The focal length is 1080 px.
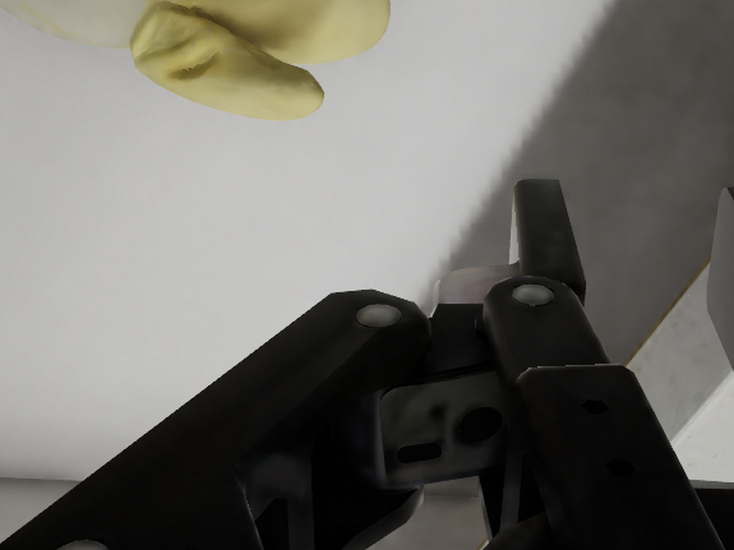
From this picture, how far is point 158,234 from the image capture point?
40.1 cm

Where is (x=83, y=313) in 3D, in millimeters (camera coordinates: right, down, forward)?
(-108, 15, 416)

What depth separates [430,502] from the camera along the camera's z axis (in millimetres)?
571

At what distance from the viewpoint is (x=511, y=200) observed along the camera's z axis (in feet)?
1.46

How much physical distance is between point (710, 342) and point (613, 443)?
0.681 ft

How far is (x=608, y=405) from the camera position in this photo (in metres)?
0.10

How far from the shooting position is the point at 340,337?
0.391ft

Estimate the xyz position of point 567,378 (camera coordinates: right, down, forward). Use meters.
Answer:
(0.019, 0.010, 0.103)

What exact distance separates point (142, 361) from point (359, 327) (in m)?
0.34

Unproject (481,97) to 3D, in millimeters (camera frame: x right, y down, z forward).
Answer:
(43, -67, 404)

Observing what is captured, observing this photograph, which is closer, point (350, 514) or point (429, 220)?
point (350, 514)

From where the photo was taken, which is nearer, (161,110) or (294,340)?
(294,340)

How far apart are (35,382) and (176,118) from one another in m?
0.13

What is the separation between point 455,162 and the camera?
0.42 m

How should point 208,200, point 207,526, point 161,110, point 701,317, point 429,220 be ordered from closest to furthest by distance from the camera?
point 207,526 → point 701,317 → point 161,110 → point 208,200 → point 429,220

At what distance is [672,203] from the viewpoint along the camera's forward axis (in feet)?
1.57

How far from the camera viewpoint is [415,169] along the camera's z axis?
0.42 metres

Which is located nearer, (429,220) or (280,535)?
(280,535)

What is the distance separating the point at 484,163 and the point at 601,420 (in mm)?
337

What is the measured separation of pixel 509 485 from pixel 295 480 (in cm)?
2.2

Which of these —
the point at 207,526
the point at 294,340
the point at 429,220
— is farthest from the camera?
the point at 429,220

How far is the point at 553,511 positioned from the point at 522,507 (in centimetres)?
1.6

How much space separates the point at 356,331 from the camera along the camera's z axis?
0.12 metres
